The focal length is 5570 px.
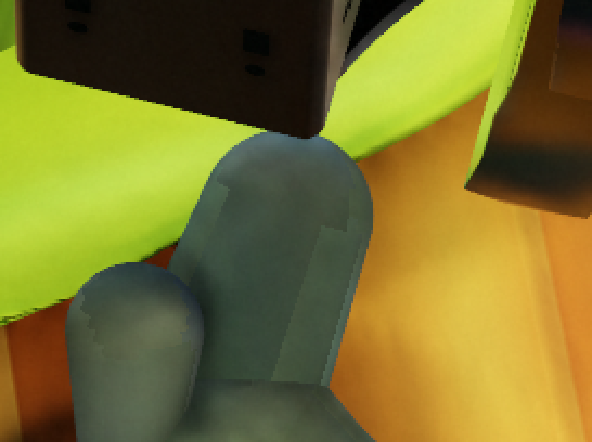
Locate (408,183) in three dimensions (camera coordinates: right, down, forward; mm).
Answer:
(13, -4, 637)

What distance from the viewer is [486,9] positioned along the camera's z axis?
0.630 metres

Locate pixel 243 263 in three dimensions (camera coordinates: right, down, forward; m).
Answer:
(-0.006, 0.004, 0.593)

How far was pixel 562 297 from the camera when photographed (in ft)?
2.069

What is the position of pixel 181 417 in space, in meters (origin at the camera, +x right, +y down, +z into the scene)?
(-0.012, 0.021, 0.590)

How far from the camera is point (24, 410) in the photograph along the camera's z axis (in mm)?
622

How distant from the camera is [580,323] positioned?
629mm

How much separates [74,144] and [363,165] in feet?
0.111

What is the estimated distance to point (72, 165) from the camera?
626 mm

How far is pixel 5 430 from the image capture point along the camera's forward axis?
62.0 cm

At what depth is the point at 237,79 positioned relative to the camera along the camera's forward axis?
482 millimetres

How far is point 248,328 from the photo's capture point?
59.3 cm

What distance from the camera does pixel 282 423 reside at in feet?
1.937
